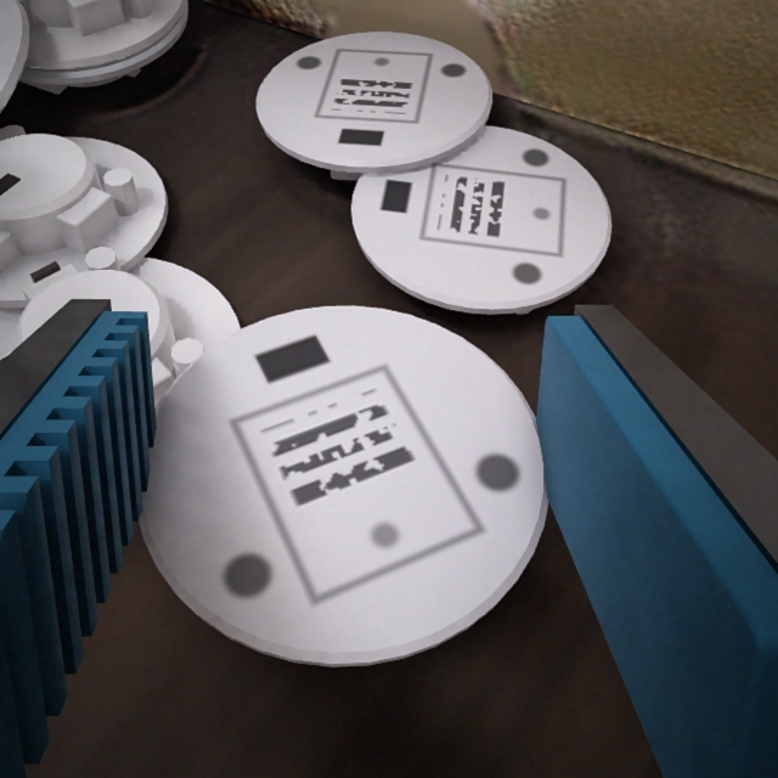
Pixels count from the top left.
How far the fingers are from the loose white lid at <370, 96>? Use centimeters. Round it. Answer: 8 centimetres
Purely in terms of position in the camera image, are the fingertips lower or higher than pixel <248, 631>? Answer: higher
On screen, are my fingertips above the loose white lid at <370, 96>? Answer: no
